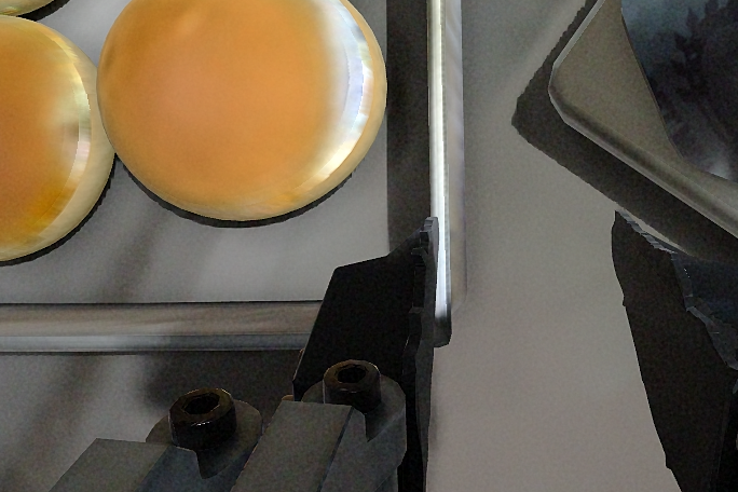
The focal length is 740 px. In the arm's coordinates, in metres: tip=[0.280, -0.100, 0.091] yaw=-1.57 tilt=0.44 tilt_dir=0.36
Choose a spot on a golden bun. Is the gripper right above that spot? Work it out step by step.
Golden bun: pixel (242, 65)
Where the gripper would land: (558, 230)
Gap right in the picture ~ -0.108 m
Gap up in the picture ~ 0.058 m
Picture right, in the arm's axes = (cos(yaw), sin(yaw)) = (cos(-1.57), sin(-1.57)) = (0.001, -1.000)
Picture up, in the arm's axes = (-sin(yaw), cos(yaw)) = (1.000, 0.001)
Move = gap right * picture right + gap up * picture up = -0.108 * (0.001, -1.000) + 0.058 * (1.000, 0.001) = (0.058, 0.108) m
Target = tip + move = (0.280, -0.100) + (0.058, 0.108) = (0.338, 0.008) m
Distance to move = sqrt(0.058**2 + 0.108**2) = 0.123 m
Lined up (within 0.02 m)? 0.123 >= 0.02, so no
